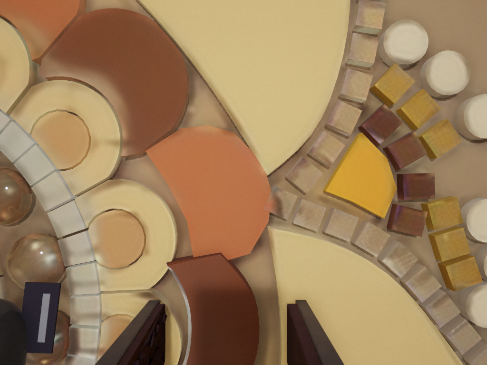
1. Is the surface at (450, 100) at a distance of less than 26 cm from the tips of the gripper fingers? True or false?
True
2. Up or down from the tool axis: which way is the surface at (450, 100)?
Up
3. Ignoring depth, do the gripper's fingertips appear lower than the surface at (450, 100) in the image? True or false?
True
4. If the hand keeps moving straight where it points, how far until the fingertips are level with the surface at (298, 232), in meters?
0.006 m
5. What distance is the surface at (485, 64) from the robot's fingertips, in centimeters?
12.6 cm
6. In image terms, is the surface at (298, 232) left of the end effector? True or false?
False
